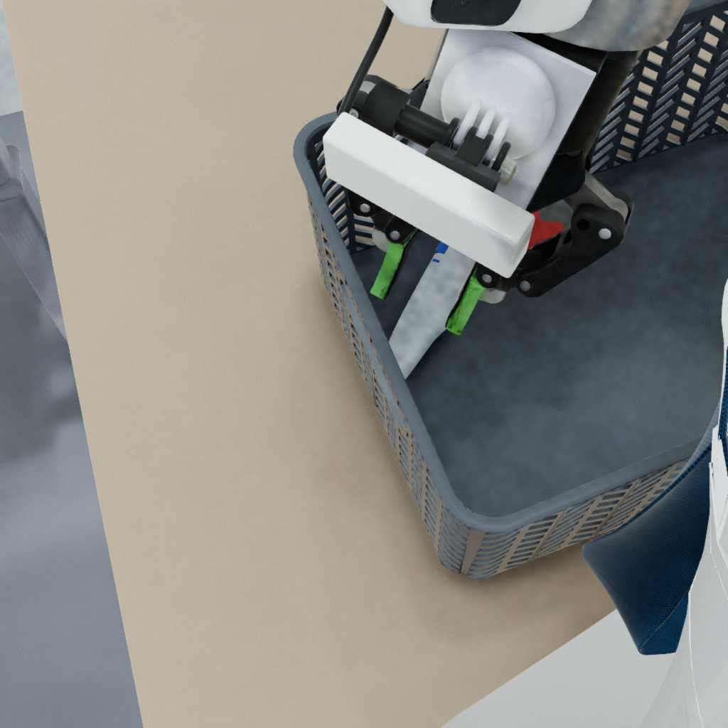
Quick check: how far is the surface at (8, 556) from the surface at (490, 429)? Roughly 1.118 m
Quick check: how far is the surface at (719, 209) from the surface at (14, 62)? Roughly 0.486 m
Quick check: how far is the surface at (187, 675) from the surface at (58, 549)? Roughly 1.043 m
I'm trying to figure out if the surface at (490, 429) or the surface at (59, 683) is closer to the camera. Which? The surface at (490, 429)
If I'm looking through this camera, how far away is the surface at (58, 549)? Roughly 1.440 m
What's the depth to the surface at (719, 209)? Roughly 0.587 m
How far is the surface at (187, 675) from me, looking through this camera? Roughly 0.472 m
